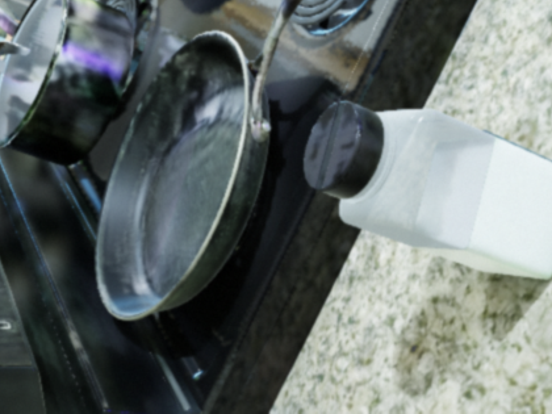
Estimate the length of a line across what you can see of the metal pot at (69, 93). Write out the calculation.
Real span ≈ 19.9 cm
Edge pixels: (42, 158), (102, 2)
Span in pixels = √((102 - 42)² + (158 - 2)²) = 167 px
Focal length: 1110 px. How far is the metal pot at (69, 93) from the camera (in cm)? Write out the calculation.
Distance from the camera = focal length × real span / span in pixels = 1110 × 19.9 / 167 = 132.3 cm
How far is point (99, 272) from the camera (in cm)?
107.1
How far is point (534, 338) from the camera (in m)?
0.72
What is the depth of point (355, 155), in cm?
65.1
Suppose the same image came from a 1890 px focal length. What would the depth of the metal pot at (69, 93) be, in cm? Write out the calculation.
Distance from the camera = focal length × real span / span in pixels = 1890 × 19.9 / 167 = 225.2 cm
